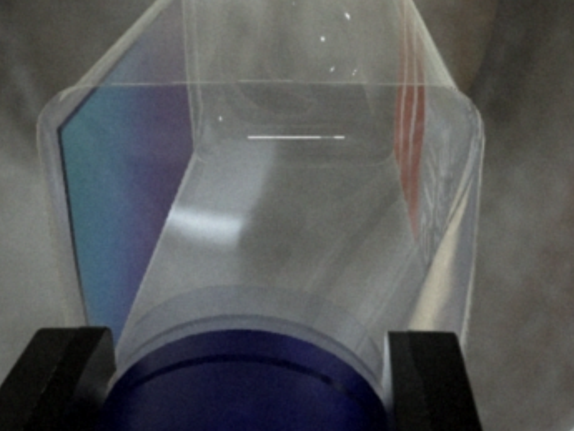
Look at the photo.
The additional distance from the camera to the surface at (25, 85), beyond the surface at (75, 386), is 0.195 metres.
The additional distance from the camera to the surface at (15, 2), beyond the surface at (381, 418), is 0.179 metres.
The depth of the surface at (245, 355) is 0.073 metres.
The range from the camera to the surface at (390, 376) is 0.073 metres.
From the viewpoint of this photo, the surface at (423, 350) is 0.077 metres away.
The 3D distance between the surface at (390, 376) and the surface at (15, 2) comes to 0.224 metres.
